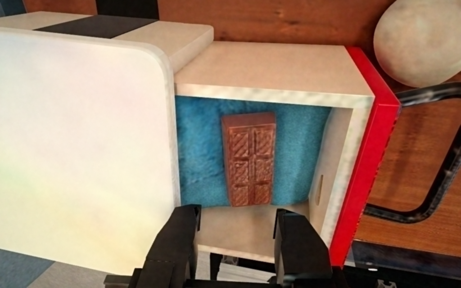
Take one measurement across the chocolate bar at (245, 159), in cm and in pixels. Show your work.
Real size ≈ 3.1 cm
Endpoints: (224, 161), (274, 157)
Apparent size = √((274 − 224)² + (161 − 157)²) = 50 px
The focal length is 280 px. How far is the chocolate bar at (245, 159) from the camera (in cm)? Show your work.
Depth = focal length × real size ÷ apparent size = 280 × 3.1 ÷ 50 = 17.4 cm
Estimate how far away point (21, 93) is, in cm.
11.7
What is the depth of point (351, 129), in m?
0.114
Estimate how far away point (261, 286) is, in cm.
10.2
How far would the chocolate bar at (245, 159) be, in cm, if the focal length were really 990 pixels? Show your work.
Depth = focal length × real size ÷ apparent size = 990 × 3.1 ÷ 50 = 61.4 cm
